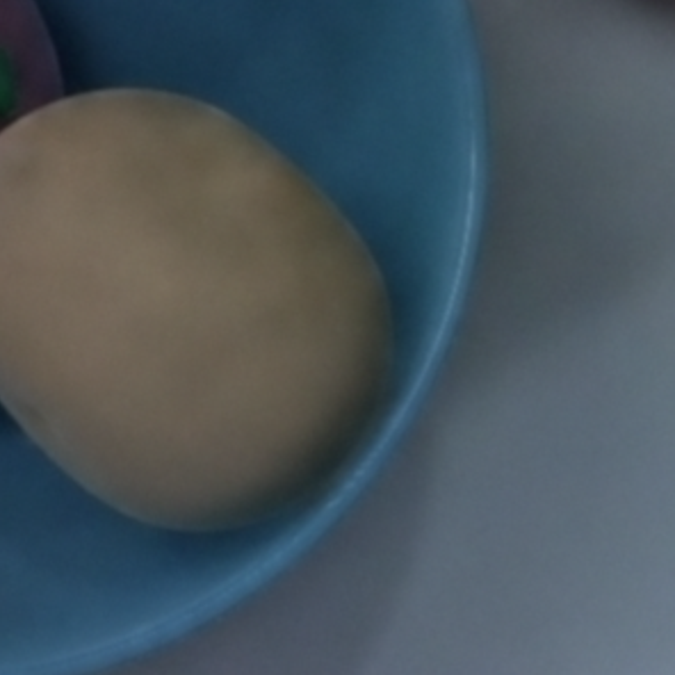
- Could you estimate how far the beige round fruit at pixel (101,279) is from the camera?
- 61.4 cm
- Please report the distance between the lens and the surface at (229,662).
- 69.3 cm
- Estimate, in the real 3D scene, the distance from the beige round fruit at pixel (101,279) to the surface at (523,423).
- 10.5 cm
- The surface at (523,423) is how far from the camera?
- 69.8 cm
